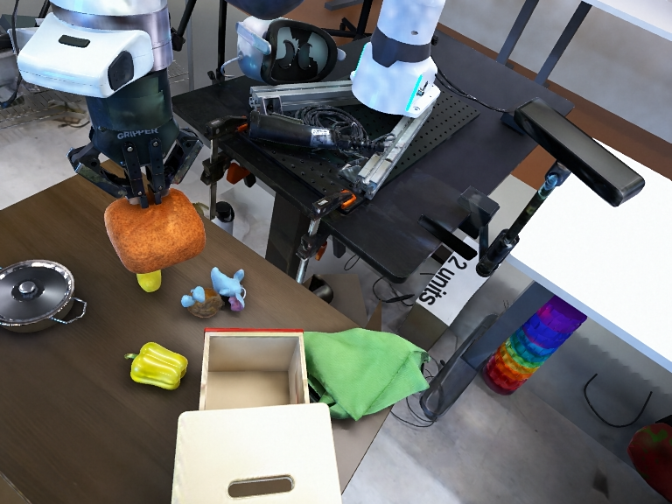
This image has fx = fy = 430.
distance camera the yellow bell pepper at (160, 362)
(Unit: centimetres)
Its depth is about 50.9 centimeters.
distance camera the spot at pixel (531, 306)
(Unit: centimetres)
Its depth is about 115.4 centimeters.
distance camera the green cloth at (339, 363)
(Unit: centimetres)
Its depth is about 57.9 centimeters.
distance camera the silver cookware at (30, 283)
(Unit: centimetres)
Its depth is about 53.5 centimeters.
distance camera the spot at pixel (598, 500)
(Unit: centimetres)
Its depth is about 127.5 centimeters.
